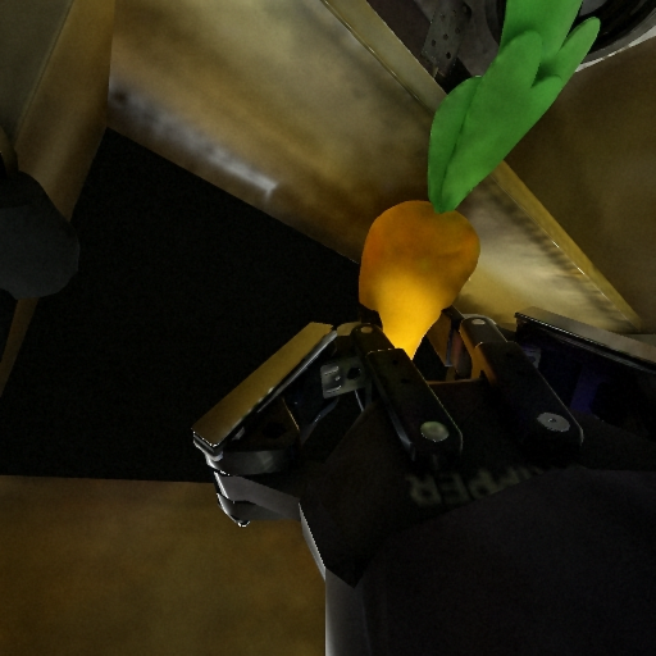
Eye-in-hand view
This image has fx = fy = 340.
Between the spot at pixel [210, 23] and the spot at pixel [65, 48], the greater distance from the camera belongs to the spot at pixel [210, 23].
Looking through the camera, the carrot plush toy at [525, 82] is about 0.083 m away.
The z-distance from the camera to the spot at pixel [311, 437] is 0.245 m.
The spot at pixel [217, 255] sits 0.197 m from the camera.
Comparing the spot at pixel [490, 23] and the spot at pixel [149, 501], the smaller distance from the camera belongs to the spot at pixel [149, 501].
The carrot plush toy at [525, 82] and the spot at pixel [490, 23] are 0.295 m apart.
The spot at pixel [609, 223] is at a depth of 0.257 m.
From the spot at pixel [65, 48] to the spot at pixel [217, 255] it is 0.131 m.
